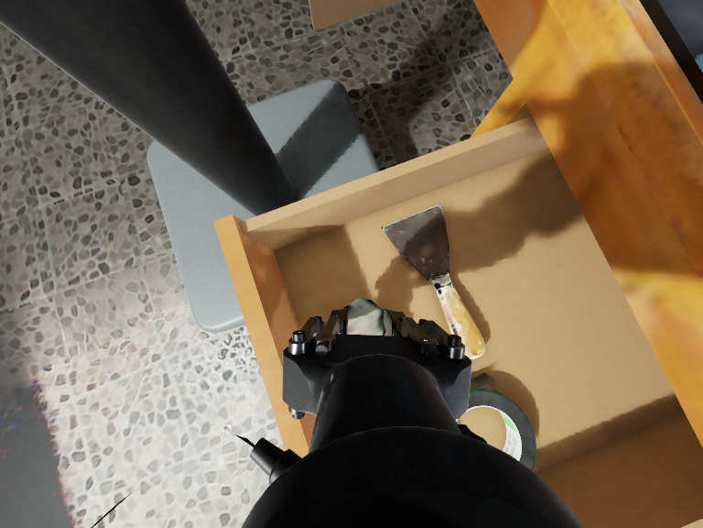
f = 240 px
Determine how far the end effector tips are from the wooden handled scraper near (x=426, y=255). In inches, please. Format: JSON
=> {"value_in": 3.8}
